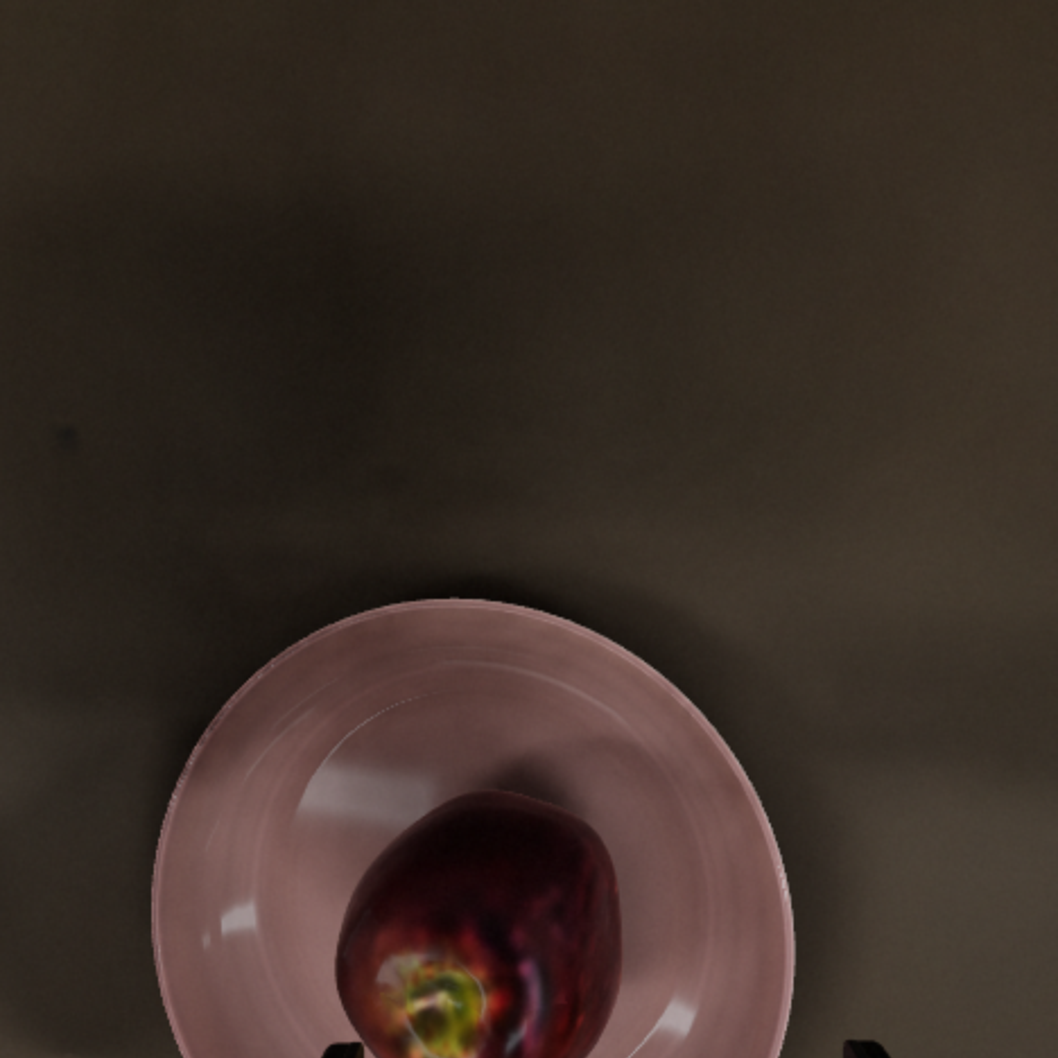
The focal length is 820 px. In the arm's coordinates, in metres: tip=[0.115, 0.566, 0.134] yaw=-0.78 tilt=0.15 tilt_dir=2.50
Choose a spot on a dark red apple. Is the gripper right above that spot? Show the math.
Dark red apple: pixel (478, 1009)
Where the gripper would land: (636, 867)
Offset right in the picture ≈ -0.030 m
Offset up in the picture ≈ -0.005 m
Picture right, in the arm's axes = (cos(yaw), sin(yaw)) = (cos(-0.78), sin(-0.78)) = (0.711, -0.703)
Picture up, in the arm's axes = (-sin(yaw), cos(yaw)) = (0.703, 0.711)
Move = offset right × picture right + offset up × picture up = -0.030 × (0.711, -0.703) + (-0.005) × (0.703, 0.711) = (-0.025, 0.018) m
Target = tip + move = (0.115, 0.566) + (-0.025, 0.018) = (0.090, 0.584) m
Length of the move = √((-0.025)² + 0.018²) = 0.031 m
Lined up (within 0.02 m)? 0.031 ≥ 0.02, so no
